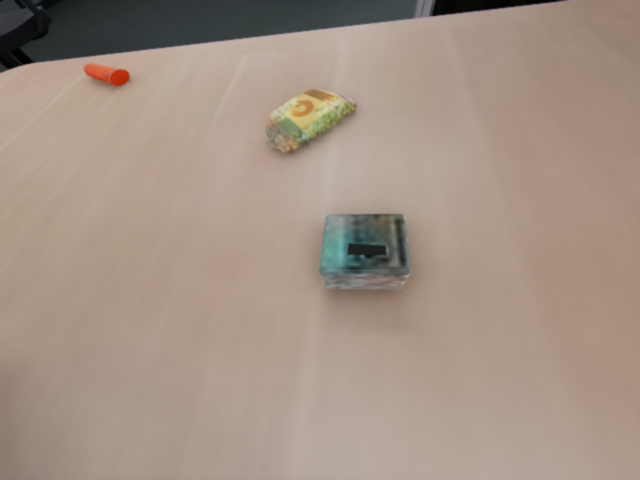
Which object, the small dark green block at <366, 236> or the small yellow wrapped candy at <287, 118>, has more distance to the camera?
Of the small dark green block at <366, 236> and the small yellow wrapped candy at <287, 118>, the camera is farther from the small yellow wrapped candy.
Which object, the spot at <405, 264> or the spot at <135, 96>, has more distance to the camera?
Of the spot at <405, 264> and the spot at <135, 96>, the camera is farther from the spot at <135, 96>.
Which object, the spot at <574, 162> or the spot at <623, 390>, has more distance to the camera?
Of the spot at <574, 162> and the spot at <623, 390>, the camera is farther from the spot at <574, 162>.
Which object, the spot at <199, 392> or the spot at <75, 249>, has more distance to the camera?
Of the spot at <199, 392> and the spot at <75, 249>, the camera is farther from the spot at <75, 249>.
